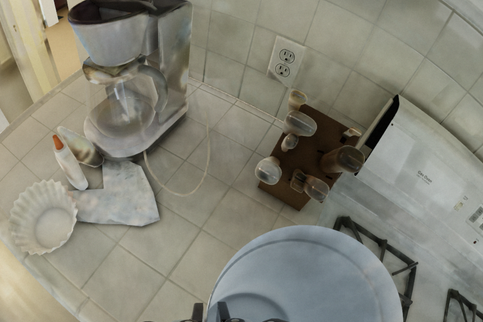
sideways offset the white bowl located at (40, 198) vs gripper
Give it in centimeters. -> 32 centimeters to the left
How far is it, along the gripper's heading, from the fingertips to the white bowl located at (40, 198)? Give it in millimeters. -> 278 millimeters
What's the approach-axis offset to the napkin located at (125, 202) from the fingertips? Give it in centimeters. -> 31 centimeters
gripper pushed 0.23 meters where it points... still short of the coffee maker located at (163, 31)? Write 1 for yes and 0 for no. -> 0
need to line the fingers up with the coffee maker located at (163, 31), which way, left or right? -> Left
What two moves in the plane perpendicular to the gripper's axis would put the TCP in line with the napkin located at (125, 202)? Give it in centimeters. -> 15 centimeters to the left, 10 centimeters up
